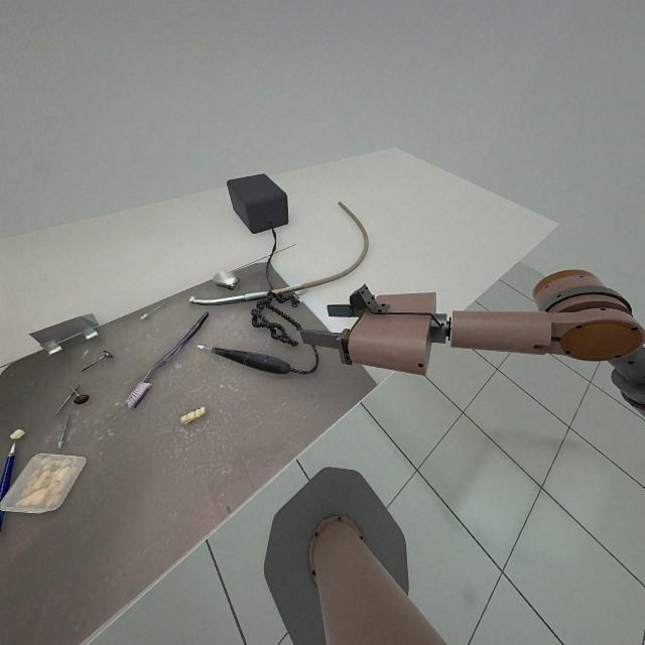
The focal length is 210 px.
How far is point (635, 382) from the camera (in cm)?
22.4
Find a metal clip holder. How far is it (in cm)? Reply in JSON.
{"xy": [55, 331], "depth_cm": 34.7}
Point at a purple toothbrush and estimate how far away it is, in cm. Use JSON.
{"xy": [136, 402], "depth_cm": 33.1}
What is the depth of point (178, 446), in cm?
30.7
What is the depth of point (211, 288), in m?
0.475
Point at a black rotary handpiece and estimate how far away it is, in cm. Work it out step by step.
Position in the image: (237, 356)
Opposite edges: (197, 346), (295, 370)
Span in pixels = √((295 - 197)² + (370 - 346)²) = 101 px
Actual span ≈ 18.4 cm
Depth = focal length × actual span / span in pixels = 210 × 18.4 / 101 = 38.3 cm
